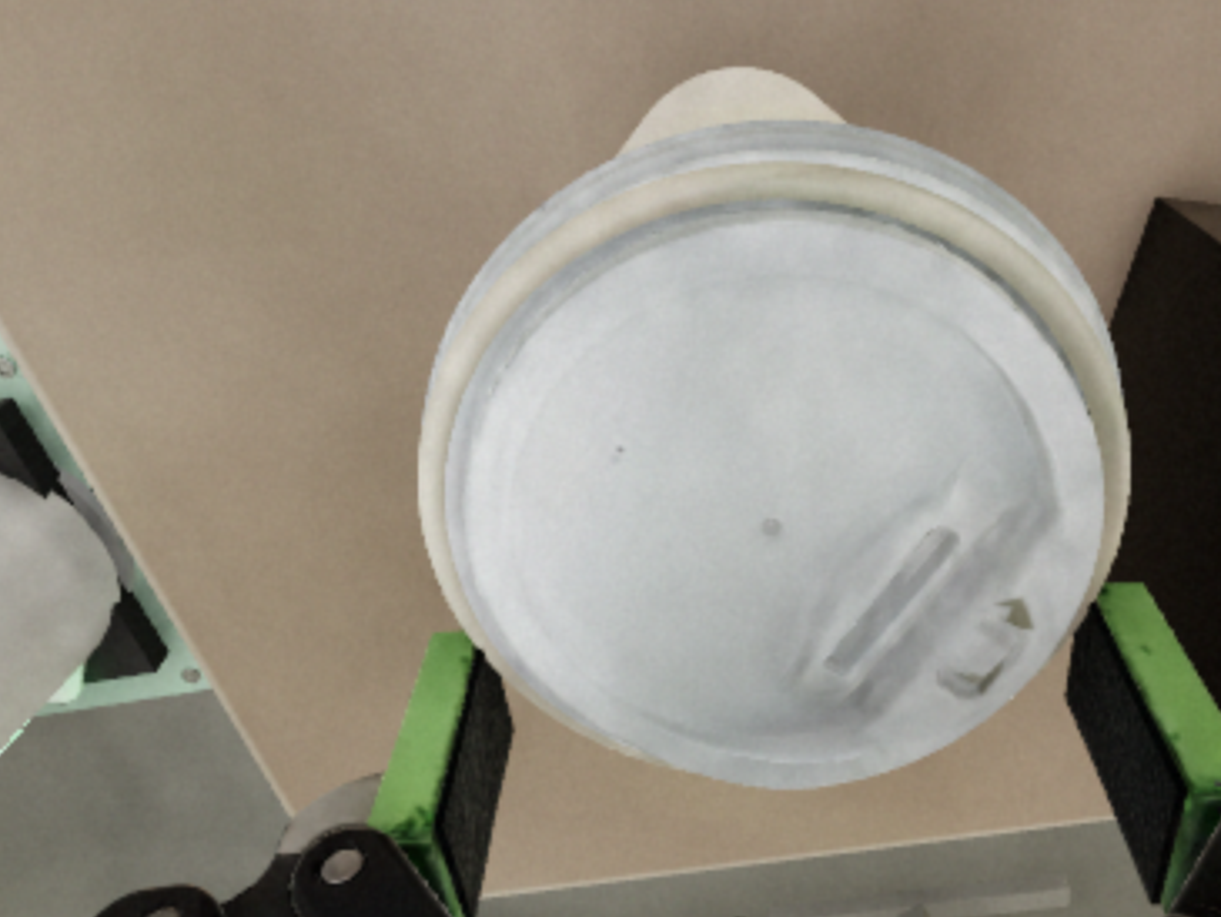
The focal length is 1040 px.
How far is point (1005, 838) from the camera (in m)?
1.815
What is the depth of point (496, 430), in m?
0.121
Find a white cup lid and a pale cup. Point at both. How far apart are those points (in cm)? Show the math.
White cup lid: pixel (891, 520), depth: about 12.9 cm
Pale cup: pixel (684, 185), depth: about 10.9 cm
Difference across the image: about 4.3 cm
Depth difference = 12.9 - 10.9 = 2.0 cm
Distance = sqrt(difference across the image^2 + depth difference^2) = sqrt(4.3^2 + 2.0^2) = 4.7 cm
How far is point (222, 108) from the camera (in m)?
0.326
